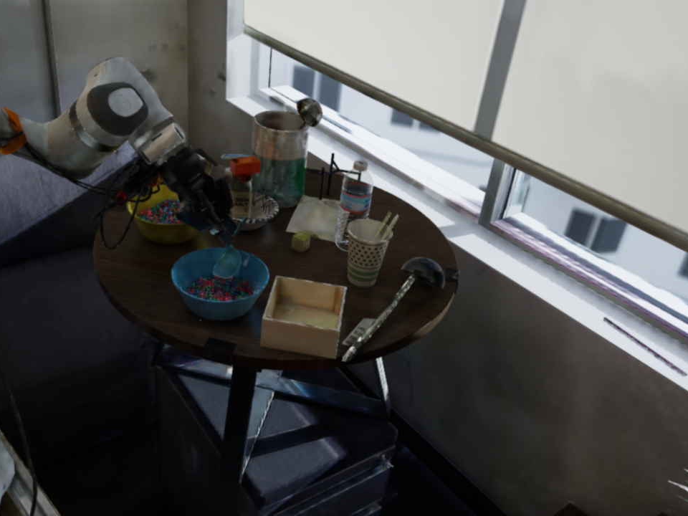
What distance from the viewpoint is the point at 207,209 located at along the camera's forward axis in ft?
3.783

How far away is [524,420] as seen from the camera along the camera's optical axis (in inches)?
75.07

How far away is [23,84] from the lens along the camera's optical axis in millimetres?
2504

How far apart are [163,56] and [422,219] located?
5.548ft

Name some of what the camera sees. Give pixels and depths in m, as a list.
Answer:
- patterned paper cup (363,261): 1.317 m
- blue bowl (191,273): 1.265 m
- water bottle (353,207): 1.399 m
- wooden box (309,315): 1.248 m
- blue scoop (223,266): 1.201 m
- long ladle (419,264): 1.322 m

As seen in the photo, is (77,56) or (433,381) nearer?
(433,381)

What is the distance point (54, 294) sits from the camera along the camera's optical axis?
88.71 inches

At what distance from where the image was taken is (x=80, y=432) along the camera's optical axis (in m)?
2.113

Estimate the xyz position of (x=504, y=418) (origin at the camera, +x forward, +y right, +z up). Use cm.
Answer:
(196.7, 45.4, -45.6)

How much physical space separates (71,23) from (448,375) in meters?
1.876

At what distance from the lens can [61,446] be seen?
2.096 meters

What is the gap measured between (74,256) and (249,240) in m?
1.287

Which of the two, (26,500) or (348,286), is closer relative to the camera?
(26,500)

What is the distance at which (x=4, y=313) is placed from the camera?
2.152m

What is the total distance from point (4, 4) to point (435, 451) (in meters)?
2.134

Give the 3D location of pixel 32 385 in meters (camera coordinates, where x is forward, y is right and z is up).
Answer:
(1.967, -0.920, -0.378)

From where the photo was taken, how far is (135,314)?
3.925ft

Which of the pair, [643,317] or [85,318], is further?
[85,318]
